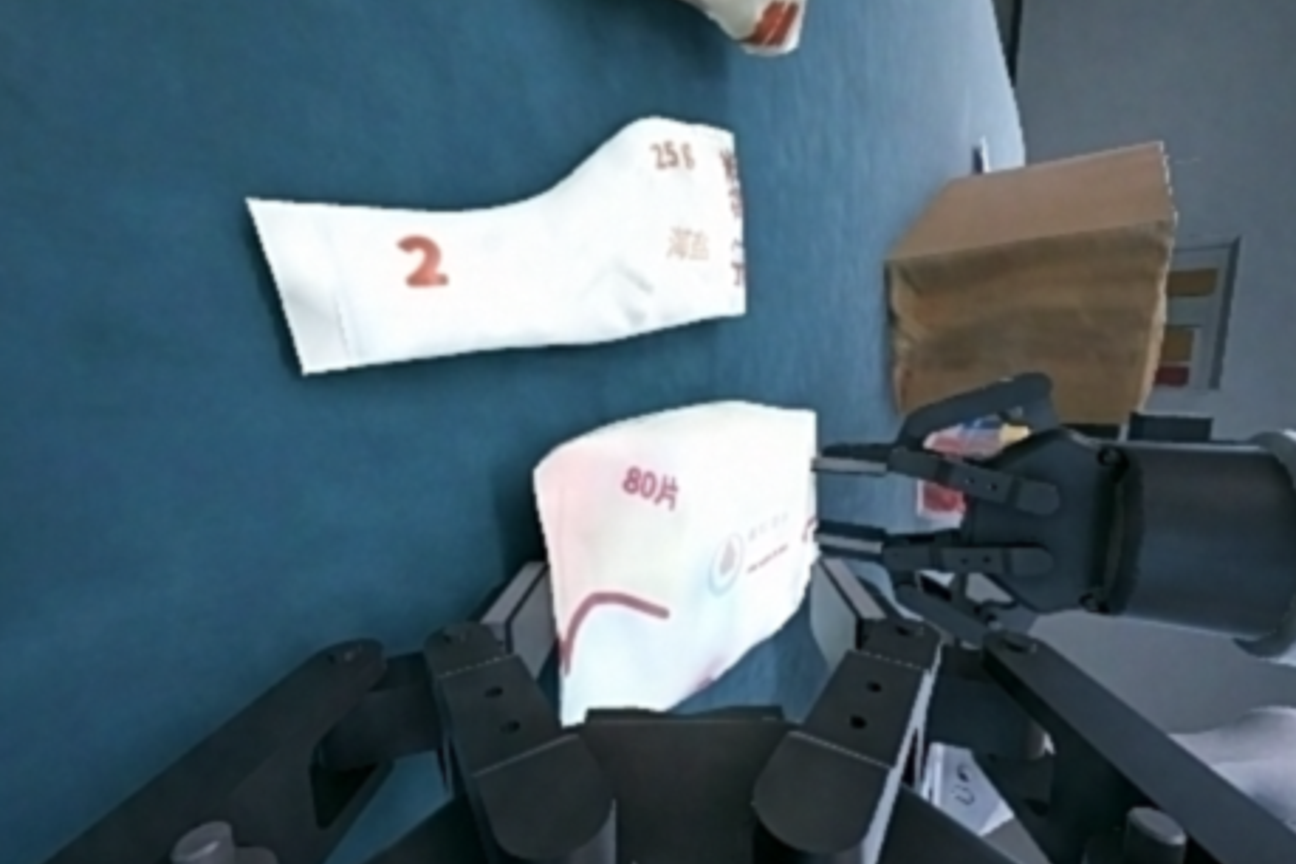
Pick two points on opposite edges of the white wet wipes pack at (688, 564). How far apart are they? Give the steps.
True span: about 9.7 cm
Endpoints: (670, 409), (703, 688)
Span in pixels = sqrt((703 - 670)^2 + (688 - 409)^2) = 281 px
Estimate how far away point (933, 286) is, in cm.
36.8
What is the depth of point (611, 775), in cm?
6.9
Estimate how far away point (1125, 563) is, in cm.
19.9
